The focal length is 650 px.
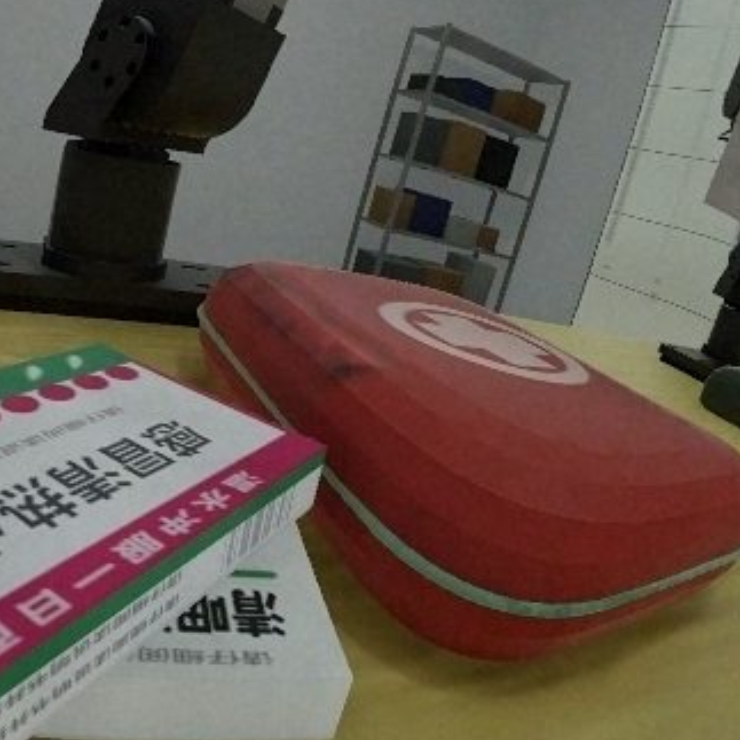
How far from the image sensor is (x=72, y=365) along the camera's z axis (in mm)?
149

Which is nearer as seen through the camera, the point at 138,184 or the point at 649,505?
the point at 649,505

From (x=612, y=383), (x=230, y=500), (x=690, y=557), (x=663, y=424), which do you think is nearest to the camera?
(x=230, y=500)

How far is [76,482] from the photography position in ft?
0.342

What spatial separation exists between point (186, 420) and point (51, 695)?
0.242 feet

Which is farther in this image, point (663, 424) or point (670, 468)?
point (663, 424)

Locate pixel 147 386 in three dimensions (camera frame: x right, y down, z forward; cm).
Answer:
(-5.4, 0.4, 15.1)

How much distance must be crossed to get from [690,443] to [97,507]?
152 millimetres

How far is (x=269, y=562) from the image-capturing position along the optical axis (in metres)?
0.126

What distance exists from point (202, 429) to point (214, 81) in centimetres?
19.2

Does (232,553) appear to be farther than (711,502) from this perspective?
No

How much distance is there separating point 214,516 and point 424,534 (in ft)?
0.144

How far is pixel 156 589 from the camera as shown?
94 mm

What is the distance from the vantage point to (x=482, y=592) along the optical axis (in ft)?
0.395

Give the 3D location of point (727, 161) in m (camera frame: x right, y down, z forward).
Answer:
(0.187, -0.113, 0.293)

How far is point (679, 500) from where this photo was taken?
0.447ft

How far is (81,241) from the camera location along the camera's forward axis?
0.279m

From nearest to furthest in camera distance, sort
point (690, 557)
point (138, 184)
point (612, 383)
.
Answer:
point (690, 557) → point (612, 383) → point (138, 184)

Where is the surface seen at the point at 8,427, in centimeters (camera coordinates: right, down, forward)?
(-7.2, 1.1, 11.4)

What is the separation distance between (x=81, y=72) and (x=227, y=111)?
0.240 feet

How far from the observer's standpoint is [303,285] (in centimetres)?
22.8

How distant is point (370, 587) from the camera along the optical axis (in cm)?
14.4

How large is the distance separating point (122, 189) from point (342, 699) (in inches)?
9.76
